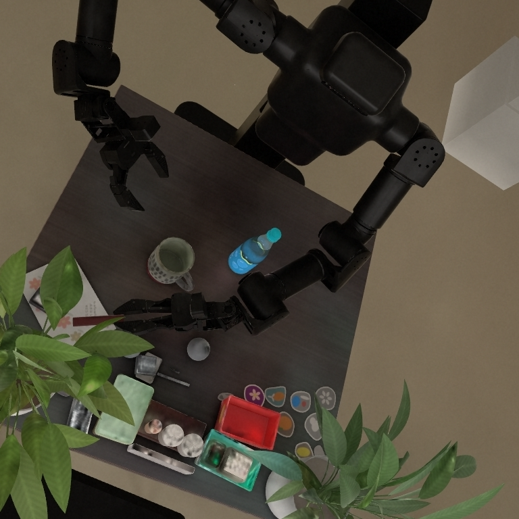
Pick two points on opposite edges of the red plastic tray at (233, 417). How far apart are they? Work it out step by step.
Real size ≈ 15.2 cm
Edge pixels: (219, 412), (276, 433)
Size in pixels = √((276 - 219)² + (433 - 412)²) = 61 px
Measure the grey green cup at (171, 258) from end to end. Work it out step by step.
Real size ≈ 11.9 cm
Edge pixels: (171, 237), (171, 283)
Size in pixels = 283 - 237 = 46 px
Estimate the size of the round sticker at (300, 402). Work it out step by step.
Real size ≈ 5.4 cm
Edge pixels: (300, 391), (300, 412)
Size in pixels = 412 - 391 = 21 px
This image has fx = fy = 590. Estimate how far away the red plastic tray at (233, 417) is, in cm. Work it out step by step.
Distance = focal length × real size / size in pixels = 590 × 15.2 / 61 = 147.0 cm
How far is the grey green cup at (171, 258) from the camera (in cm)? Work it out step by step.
Distance = focal length × real size / size in pixels = 590 × 11.9 / 46 = 152.6 cm
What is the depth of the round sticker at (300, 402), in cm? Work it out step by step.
Distance = focal length × real size / size in pixels = 590 × 5.4 / 21 = 151.7 cm
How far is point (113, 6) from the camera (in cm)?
118.6
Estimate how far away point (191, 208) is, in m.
1.625
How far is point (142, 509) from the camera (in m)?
1.538
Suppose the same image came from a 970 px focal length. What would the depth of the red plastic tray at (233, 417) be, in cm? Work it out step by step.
Distance = focal length × real size / size in pixels = 970 × 15.2 / 61 = 241.7 cm
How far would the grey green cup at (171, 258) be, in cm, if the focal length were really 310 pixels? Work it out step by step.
Distance = focal length × real size / size in pixels = 310 × 11.9 / 46 = 80.2 cm
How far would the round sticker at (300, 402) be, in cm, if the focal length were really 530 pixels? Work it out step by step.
Distance = focal length × real size / size in pixels = 530 × 5.4 / 21 = 136.3 cm
